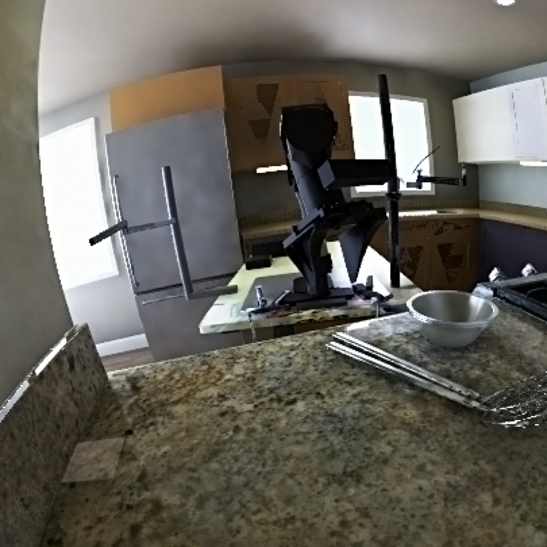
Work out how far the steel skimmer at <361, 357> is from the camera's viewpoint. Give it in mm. 385 mm
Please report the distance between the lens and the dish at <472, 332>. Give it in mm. 358 mm
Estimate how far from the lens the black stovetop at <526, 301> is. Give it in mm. 454 mm
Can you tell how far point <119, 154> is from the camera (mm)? 1736 mm
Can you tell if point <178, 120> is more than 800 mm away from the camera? yes
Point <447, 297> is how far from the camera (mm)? 462 mm
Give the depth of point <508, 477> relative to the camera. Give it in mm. 168 mm
